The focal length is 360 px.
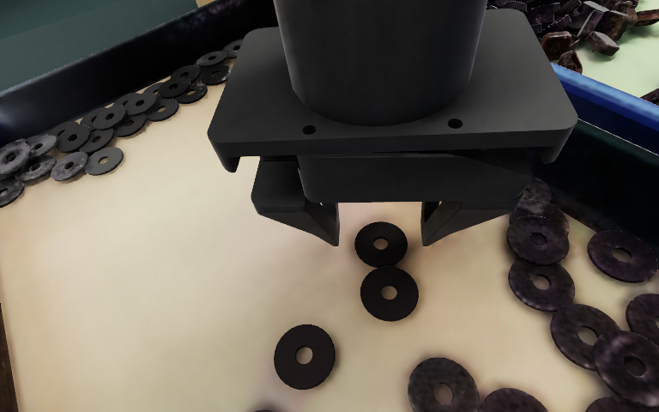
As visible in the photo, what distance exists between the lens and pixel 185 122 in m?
0.298

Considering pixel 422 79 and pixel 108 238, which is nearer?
pixel 422 79

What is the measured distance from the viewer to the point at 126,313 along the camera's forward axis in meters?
0.199

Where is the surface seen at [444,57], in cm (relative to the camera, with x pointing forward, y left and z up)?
(8.8, -2.8, 3.6)

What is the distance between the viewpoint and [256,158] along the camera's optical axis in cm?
26.1

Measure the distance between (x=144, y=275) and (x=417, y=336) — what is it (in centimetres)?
15.7

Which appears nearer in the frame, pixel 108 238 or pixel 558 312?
pixel 558 312

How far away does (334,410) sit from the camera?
0.518 feet

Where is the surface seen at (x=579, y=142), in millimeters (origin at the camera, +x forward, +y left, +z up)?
(188, -130, 33)

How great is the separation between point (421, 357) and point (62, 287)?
20.8cm

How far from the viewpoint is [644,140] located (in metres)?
0.198

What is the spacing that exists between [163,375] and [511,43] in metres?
0.203

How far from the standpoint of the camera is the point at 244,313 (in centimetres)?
19.0

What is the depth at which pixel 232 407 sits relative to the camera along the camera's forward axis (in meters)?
0.164

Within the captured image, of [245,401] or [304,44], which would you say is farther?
[245,401]

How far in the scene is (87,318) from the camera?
200mm

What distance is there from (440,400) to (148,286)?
0.165m
